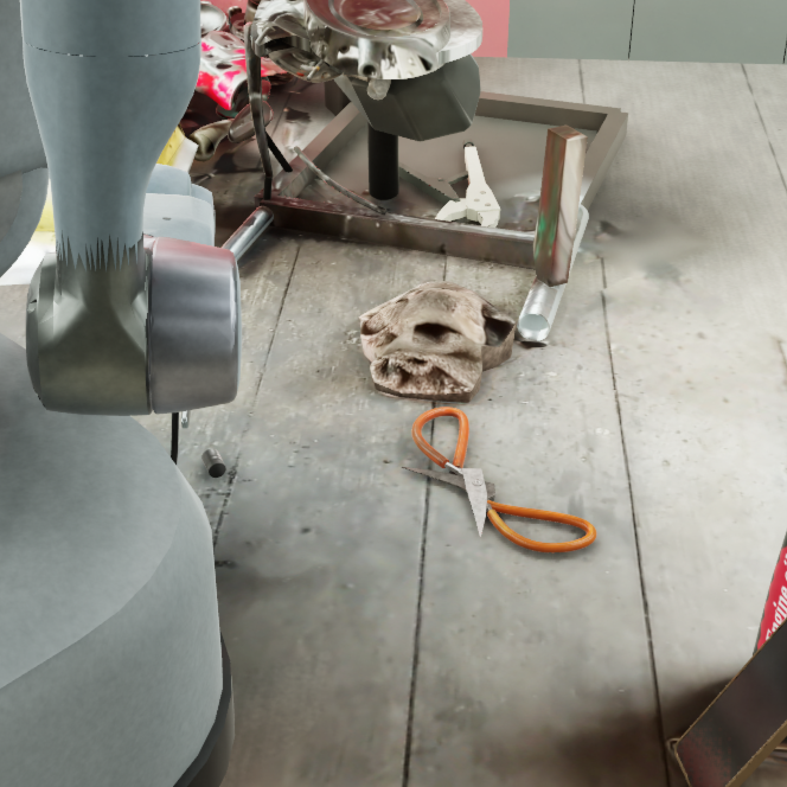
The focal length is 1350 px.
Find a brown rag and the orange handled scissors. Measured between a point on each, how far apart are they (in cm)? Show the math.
Brown rag: pixel (464, 339), depth ≈ 139.3 cm
Orange handled scissors: pixel (466, 482), depth ≈ 124.3 cm
Difference in the image plane ≈ 13.1 cm
Depth difference = 139.3 - 124.3 = 15.0 cm
Straight-line distance = sqrt(difference in the image plane^2 + depth difference^2) = sqrt(13.1^2 + 15.0^2) = 19.9 cm
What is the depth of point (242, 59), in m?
1.91
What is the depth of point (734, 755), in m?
0.93
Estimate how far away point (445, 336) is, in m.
1.40
